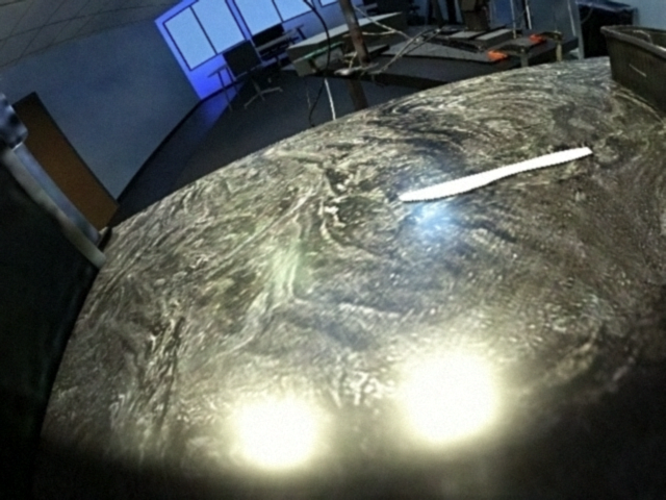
I'm checking: the spot at (x=347, y=205) further than 40 centimetres from the camera? Reply YES or NO. NO
Which is the far one, the white knife @ (x=461, y=184) or the spot at (x=560, y=448)? The white knife @ (x=461, y=184)
Depth estimate for the spot at (x=588, y=165), please. 19 centimetres
The spot at (x=608, y=246) or the spot at (x=375, y=49), which one's closer? The spot at (x=608, y=246)
